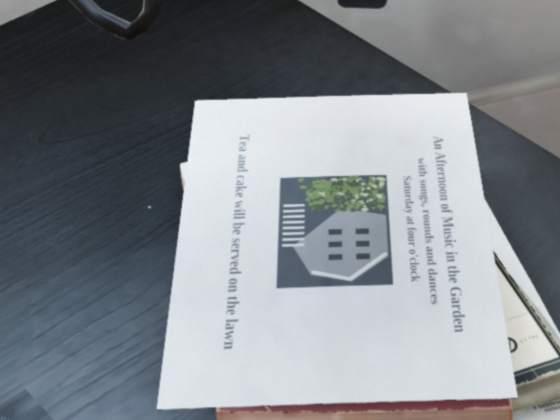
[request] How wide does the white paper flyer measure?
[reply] 128 millimetres
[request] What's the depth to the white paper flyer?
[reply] 474 millimetres
